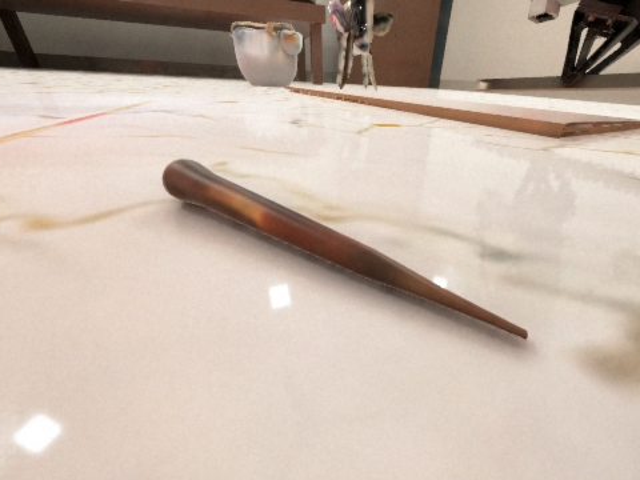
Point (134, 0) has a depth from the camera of 1.453 m.
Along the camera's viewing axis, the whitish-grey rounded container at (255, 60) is 0.995 m out.
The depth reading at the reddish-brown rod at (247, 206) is 0.080 m.
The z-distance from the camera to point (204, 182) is 0.091 m.
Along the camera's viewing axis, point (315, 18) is 1.557 m out.
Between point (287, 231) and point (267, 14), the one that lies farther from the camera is point (267, 14).
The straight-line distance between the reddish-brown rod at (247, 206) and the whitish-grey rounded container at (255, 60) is 1.110 m.
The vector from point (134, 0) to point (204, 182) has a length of 1.926 m.
